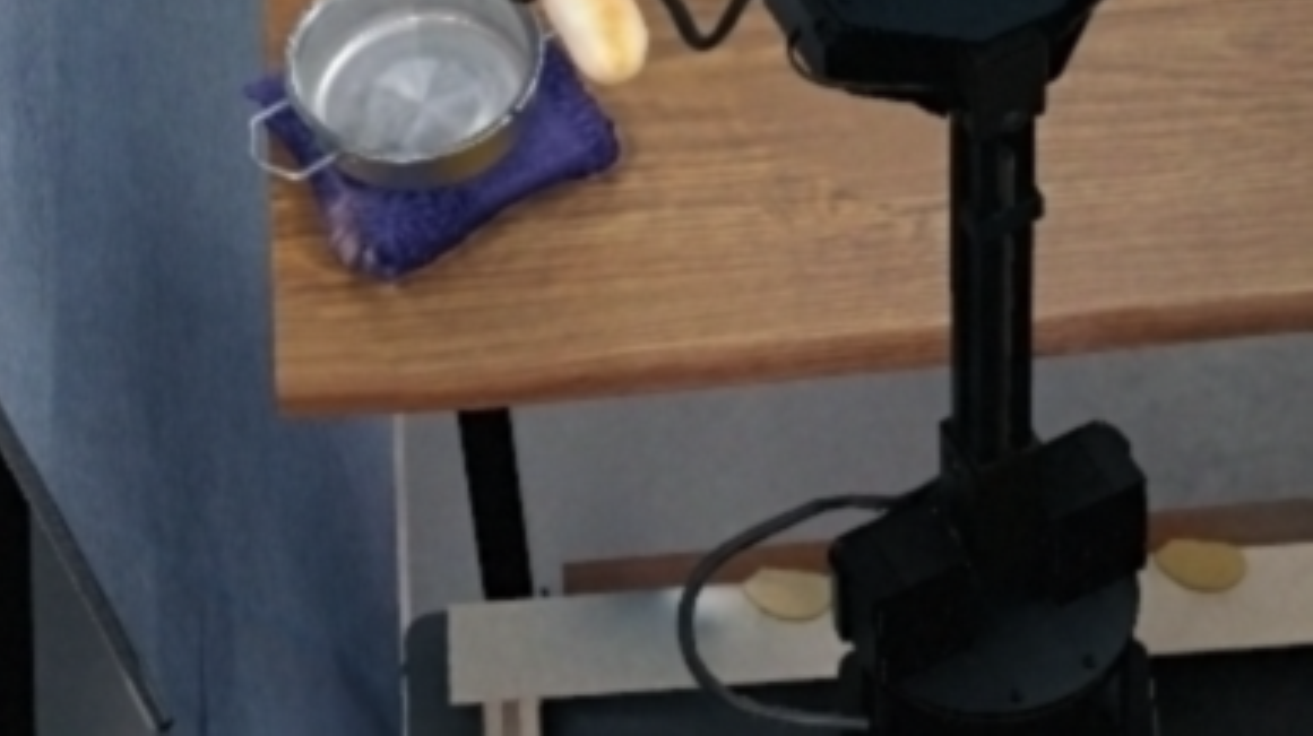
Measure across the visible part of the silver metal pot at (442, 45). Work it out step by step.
Real span ≈ 9.8 cm
Edge pixels: (288, 40), (528, 120)
Apparent span = sqrt((528 - 288)^2 + (120 - 40)^2) = 253 px
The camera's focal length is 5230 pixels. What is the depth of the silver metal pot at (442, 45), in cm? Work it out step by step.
Depth = focal length * real span / apparent span = 5230 * 9.8 / 253 = 202.6 cm
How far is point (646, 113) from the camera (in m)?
2.031
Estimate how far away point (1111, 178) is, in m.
1.989
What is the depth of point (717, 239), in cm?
199.1
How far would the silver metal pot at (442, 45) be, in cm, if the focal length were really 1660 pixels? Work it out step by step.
Depth = focal length * real span / apparent span = 1660 * 9.8 / 253 = 64.3 cm
